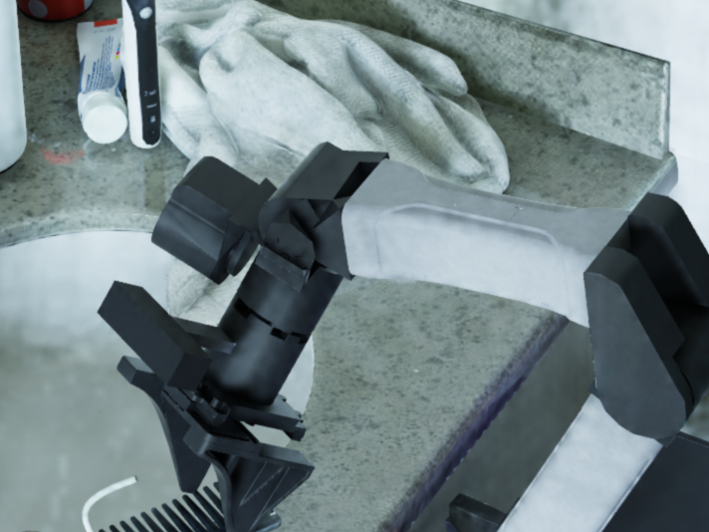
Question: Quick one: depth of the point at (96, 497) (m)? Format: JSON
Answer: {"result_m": 2.91}

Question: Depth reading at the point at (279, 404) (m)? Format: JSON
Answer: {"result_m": 3.31}

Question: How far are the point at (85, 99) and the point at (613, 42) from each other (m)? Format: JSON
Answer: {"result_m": 0.40}

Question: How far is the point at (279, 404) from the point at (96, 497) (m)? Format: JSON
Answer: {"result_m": 0.42}

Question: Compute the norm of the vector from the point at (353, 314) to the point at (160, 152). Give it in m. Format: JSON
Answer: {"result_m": 0.24}

